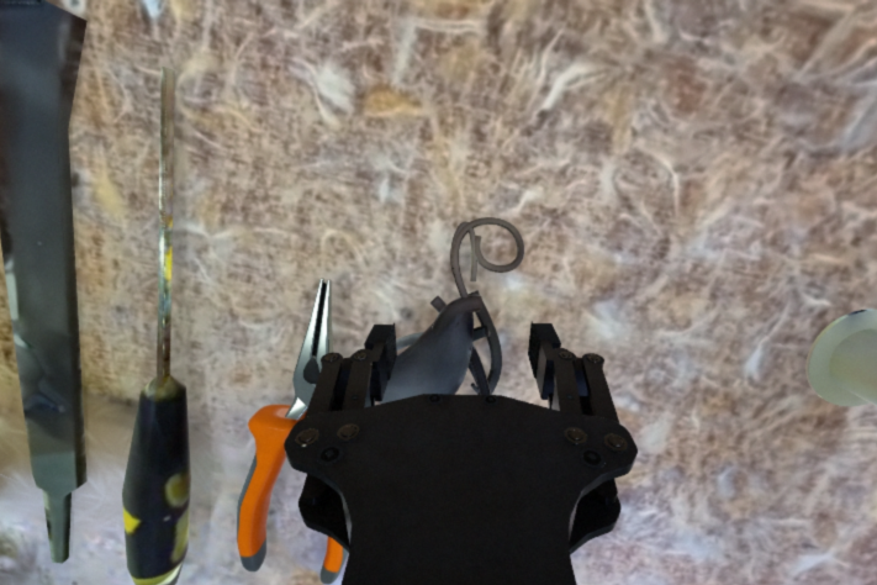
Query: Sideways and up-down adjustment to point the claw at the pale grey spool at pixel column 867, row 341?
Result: Depth aside, aligning with the pale grey spool at pixel column 867, row 341 needs a move of 193 millimetres right and 8 millimetres down.
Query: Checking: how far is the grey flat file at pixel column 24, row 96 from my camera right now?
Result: The distance between the camera and the grey flat file at pixel column 24, row 96 comes out to 161 millimetres.
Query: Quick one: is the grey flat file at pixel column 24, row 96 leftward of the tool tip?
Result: yes
